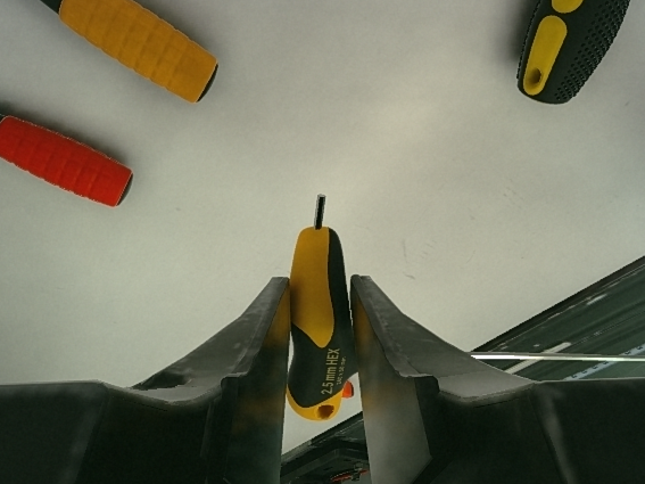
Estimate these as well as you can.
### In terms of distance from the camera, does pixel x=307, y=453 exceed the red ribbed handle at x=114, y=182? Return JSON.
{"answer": true}

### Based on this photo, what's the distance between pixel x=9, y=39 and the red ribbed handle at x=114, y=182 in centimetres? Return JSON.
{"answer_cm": 6.7}

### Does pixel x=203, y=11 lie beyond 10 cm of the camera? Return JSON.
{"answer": true}

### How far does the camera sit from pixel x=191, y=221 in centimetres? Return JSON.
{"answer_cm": 26.5}

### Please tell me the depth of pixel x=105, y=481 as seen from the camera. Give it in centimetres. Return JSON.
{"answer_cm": 3.3}

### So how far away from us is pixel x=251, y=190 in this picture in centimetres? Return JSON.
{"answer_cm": 25.0}

